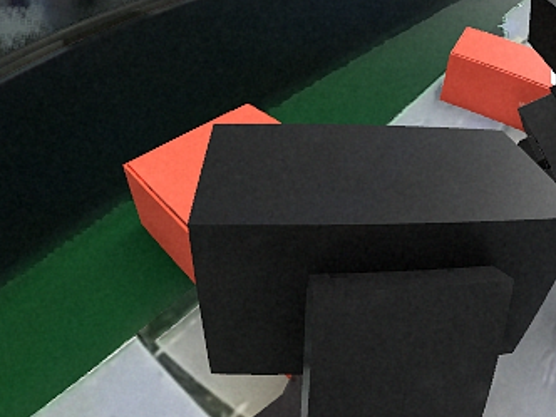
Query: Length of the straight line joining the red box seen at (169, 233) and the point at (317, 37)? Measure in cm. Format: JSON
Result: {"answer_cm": 36.6}
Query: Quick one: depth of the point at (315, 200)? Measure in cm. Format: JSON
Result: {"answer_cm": 4.0}
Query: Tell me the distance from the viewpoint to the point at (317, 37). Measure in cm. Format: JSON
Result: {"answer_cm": 48.2}
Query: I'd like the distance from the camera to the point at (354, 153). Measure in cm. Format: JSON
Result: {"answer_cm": 4.8}
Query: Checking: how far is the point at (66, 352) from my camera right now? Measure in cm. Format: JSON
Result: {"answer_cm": 20.1}
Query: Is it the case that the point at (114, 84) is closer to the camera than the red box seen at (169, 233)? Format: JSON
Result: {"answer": false}
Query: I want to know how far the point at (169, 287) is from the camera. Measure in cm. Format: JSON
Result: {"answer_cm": 23.4}
